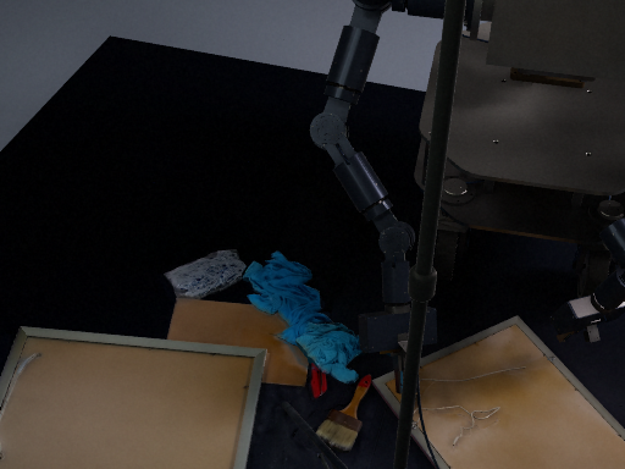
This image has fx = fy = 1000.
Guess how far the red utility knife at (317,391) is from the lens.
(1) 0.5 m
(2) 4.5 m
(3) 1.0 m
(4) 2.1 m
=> (4) 2.1 m
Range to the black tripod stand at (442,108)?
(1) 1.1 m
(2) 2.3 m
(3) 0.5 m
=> (1) 1.1 m
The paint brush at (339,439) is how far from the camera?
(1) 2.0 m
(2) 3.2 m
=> (1) 2.0 m
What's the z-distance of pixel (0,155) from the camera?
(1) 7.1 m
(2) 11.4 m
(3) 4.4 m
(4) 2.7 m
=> (4) 2.7 m
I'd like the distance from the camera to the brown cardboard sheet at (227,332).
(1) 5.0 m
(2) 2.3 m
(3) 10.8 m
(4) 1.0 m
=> (2) 2.3 m
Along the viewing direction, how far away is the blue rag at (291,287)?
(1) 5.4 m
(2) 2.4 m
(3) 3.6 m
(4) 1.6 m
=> (2) 2.4 m
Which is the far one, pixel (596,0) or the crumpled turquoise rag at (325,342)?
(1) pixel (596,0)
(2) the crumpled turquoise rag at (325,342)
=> (2) the crumpled turquoise rag at (325,342)
